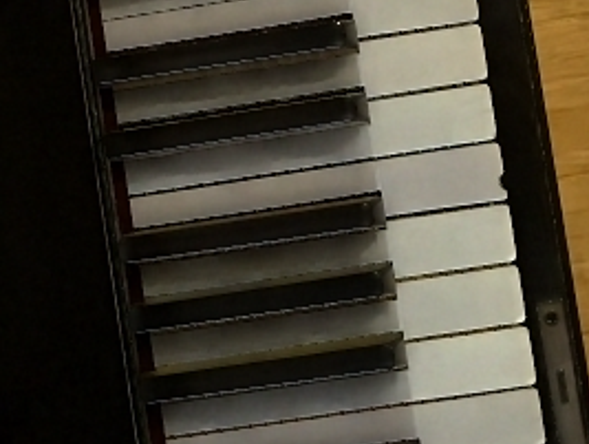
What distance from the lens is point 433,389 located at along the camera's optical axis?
597mm

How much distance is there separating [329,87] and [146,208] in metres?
0.09

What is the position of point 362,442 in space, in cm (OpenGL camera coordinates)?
(2.6, -8.5, -59.8)

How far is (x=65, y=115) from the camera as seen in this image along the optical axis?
0.52m

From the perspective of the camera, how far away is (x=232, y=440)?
60.0 centimetres

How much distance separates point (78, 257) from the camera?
1.691 ft

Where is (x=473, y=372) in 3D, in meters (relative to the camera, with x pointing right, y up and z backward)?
(0.069, -0.058, -0.596)

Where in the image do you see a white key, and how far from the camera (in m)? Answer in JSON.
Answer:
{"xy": [422, 250], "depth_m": 0.595}

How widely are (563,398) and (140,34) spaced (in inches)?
8.73

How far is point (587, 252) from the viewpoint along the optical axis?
1.35 metres

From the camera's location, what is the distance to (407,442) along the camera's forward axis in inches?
23.62

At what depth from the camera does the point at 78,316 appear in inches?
20.21

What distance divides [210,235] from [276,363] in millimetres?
55

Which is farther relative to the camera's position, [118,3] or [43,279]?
[118,3]

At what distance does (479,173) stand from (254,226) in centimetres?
9.0

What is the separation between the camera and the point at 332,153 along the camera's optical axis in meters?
0.59
